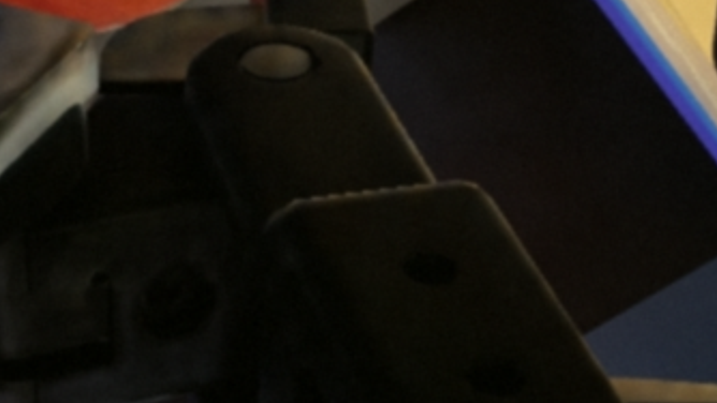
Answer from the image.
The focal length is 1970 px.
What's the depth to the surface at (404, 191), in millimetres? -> 106 mm
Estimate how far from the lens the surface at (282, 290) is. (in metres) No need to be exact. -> 0.11 m
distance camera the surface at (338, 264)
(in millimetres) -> 100 mm
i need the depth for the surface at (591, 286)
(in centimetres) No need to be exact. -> 35 cm
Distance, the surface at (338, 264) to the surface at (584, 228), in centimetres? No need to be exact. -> 27 cm
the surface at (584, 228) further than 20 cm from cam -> yep
